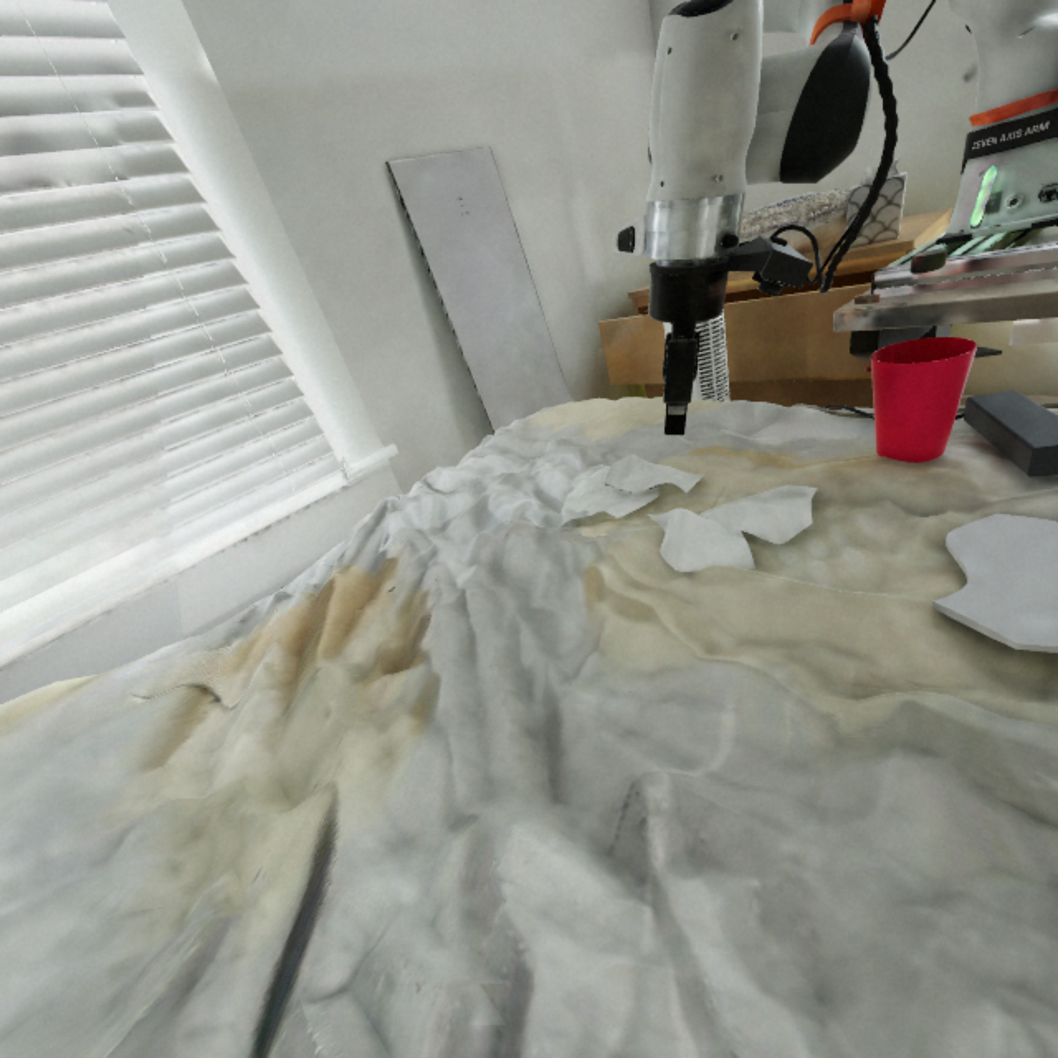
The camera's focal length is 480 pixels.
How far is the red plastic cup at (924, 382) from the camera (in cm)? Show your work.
True size ≈ 12.2 cm
Opposite edges: (924, 339), (924, 462)
Apparent size = 462 − 339 = 123 px
Distance from the camera = focal length × true size / apparent size = 480 × 12.2 / 123 = 47.6 cm
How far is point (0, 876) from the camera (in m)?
0.360
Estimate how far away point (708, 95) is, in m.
0.373
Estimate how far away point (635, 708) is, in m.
0.370
